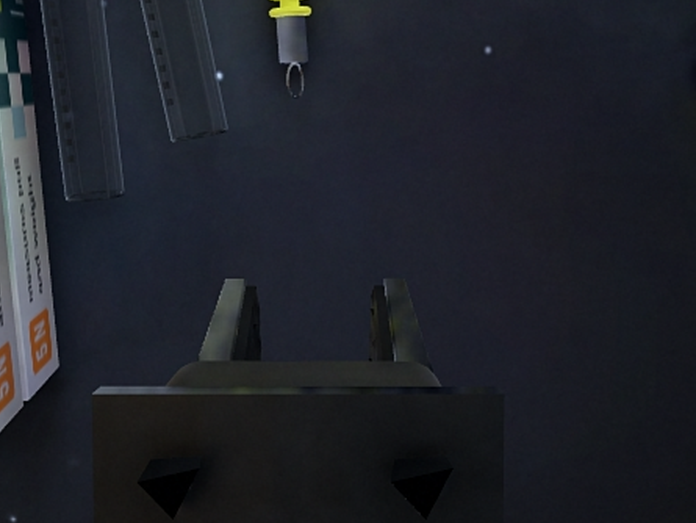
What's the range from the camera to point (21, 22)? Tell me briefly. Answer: 0.240 metres.
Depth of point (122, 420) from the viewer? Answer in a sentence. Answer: The depth is 0.050 metres.
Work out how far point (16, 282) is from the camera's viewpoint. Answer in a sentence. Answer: It's 0.236 metres away.
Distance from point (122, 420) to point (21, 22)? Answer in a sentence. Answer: I get 0.228 metres.
